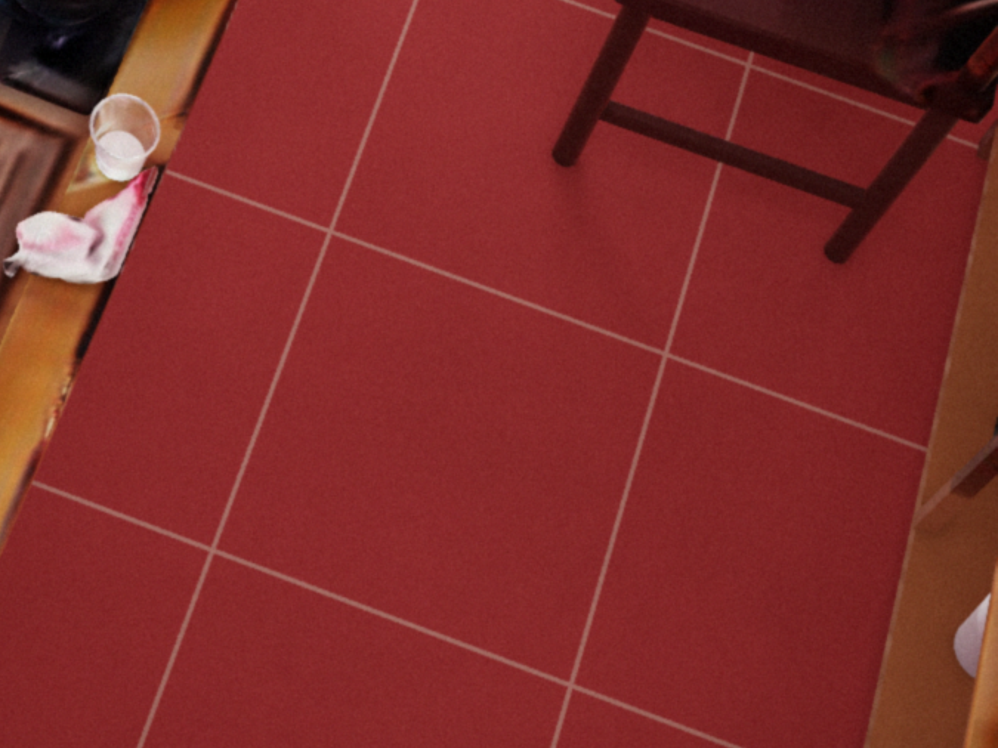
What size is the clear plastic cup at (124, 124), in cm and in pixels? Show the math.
True size ≈ 7.3 cm
Opposite edges: (124, 94), (124, 180)
Apparent size = 180 - 94 = 86 px
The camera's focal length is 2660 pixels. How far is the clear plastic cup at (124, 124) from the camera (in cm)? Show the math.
Distance = focal length * true size / apparent size = 2660 * 7.3 / 86 = 225.8 cm
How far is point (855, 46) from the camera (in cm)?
271.6
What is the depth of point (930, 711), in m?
2.717
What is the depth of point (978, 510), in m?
2.833
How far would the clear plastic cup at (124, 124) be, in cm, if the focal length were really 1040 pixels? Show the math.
Distance = focal length * true size / apparent size = 1040 * 7.3 / 86 = 88.3 cm
